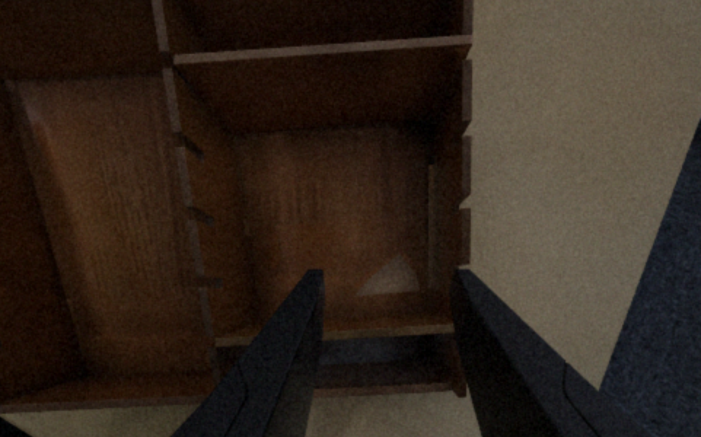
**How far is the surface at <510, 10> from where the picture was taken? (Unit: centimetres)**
The depth is 24.7cm.

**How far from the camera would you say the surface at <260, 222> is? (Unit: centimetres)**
Around 16.9cm.

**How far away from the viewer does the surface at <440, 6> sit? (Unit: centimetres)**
It's 12.5cm away.

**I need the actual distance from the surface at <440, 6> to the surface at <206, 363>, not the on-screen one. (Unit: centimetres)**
The distance is about 20.4cm.

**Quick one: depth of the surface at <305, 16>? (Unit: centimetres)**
I'd estimate 12.9cm.

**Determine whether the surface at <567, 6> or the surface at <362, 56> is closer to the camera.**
The surface at <362, 56>, it seems.

